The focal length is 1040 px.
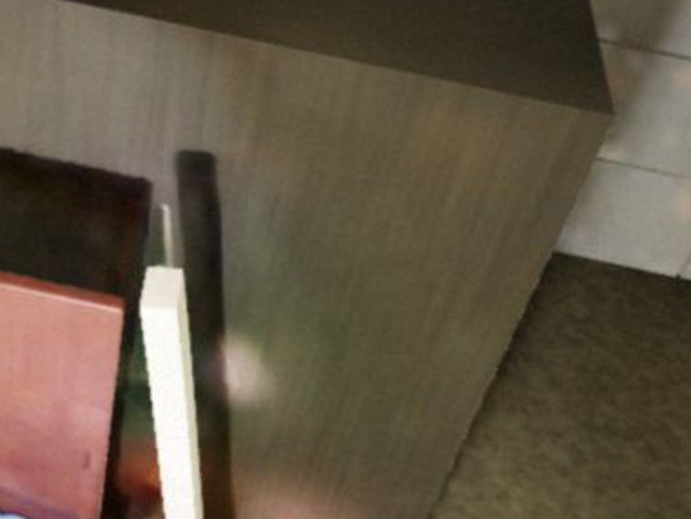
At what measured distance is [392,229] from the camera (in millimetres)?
2291

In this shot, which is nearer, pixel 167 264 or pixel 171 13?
pixel 171 13

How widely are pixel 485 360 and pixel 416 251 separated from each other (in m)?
0.375

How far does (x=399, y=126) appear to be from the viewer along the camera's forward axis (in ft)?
6.931

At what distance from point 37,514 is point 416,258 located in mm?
977

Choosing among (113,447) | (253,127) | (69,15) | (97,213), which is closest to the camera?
(69,15)

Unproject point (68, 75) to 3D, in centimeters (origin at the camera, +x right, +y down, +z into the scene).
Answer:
(-56.8, -37.8, 208.3)

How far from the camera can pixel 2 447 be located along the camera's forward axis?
6.425 ft

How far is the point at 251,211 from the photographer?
228.6cm

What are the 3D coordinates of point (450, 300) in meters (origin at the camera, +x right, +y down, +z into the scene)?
(0.238, 0.093, 2.417)

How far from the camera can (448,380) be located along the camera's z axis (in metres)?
2.592

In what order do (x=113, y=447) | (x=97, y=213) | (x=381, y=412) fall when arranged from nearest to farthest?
(x=97, y=213)
(x=381, y=412)
(x=113, y=447)

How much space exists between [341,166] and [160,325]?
2.235 feet

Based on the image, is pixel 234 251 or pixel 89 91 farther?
pixel 234 251

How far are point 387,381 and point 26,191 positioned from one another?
994 millimetres

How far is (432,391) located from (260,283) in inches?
20.79

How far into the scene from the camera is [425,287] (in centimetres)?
239.7

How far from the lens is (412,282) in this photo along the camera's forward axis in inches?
94.04

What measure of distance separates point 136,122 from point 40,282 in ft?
1.857

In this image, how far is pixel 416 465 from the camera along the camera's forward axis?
281.9cm

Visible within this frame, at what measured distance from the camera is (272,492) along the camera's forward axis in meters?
2.956

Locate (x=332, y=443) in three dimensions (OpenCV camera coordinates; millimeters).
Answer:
(-35, 488, 2790)

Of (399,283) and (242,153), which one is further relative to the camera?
(399,283)
